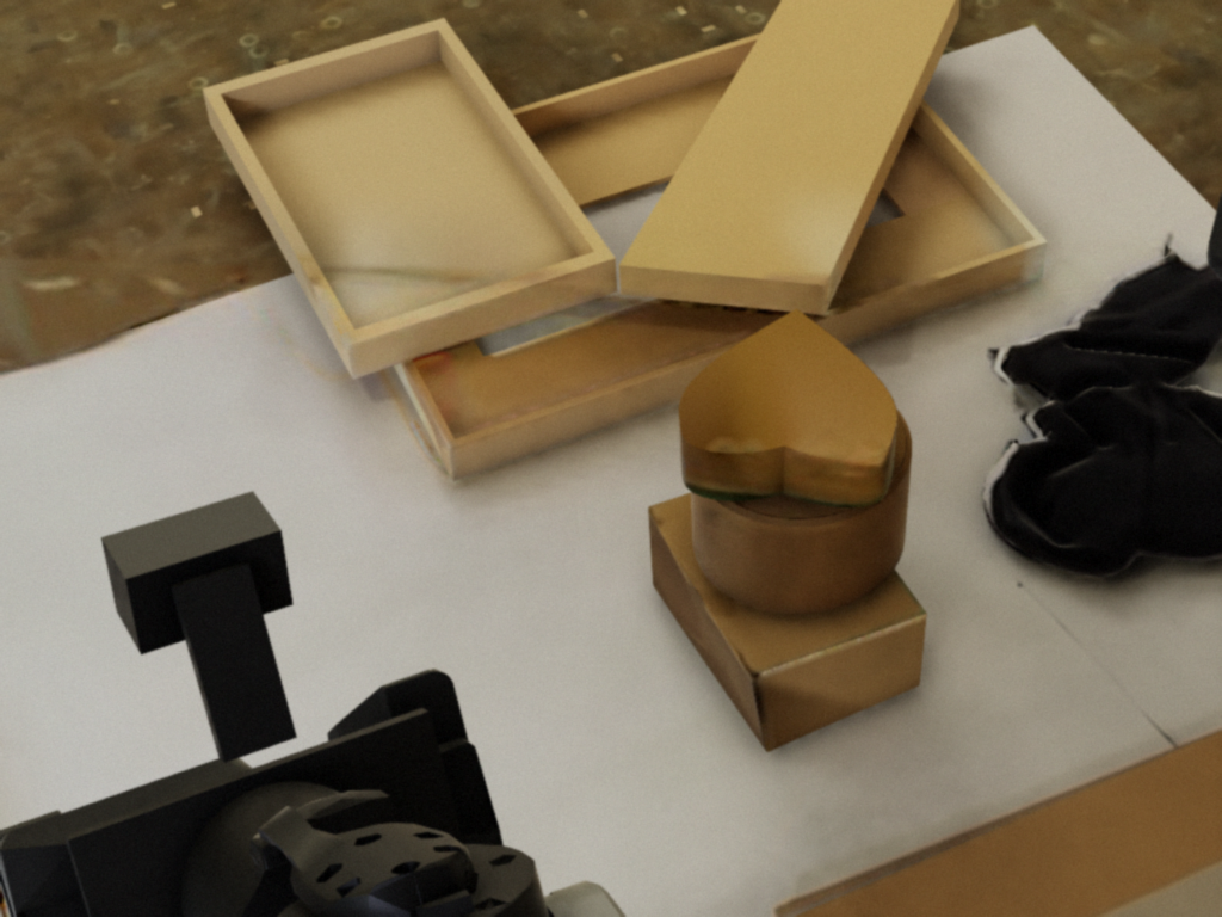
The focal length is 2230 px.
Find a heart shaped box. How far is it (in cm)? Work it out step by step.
Pixel: (804, 482)
Edge pixels: (681, 473), (893, 463)
Span in the image = √((893 − 681)² + (473 − 463)²) = 212 px
True span ≈ 7.6 cm
Distance from the camera = focal length × true span ÷ span in the image = 2230 × 7.6 ÷ 212 = 79.9 cm
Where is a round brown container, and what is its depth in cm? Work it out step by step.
Pixel: (745, 541)
Edge pixels: (705, 574), (909, 491)
Span in the image = √((909 − 705)² + (574 − 491)²) = 220 px
True span ≈ 8.3 cm
Distance from the camera = focal length × true span ÷ span in the image = 2230 × 8.3 ÷ 220 = 84.1 cm
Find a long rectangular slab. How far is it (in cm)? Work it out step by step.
Pixel: (831, 130)
Edge pixels: (712, 112), (881, 188)
Span in the image = √((881 − 712)² + (188 − 112)²) = 185 px
True span ≈ 9.0 cm
Distance from the camera = focal length × true span ÷ span in the image = 2230 × 9.0 ÷ 185 = 108.5 cm
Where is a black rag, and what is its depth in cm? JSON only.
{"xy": [1103, 369], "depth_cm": 95.5}
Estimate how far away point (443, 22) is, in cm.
110.5
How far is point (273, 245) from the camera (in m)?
1.06
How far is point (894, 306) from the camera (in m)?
0.99
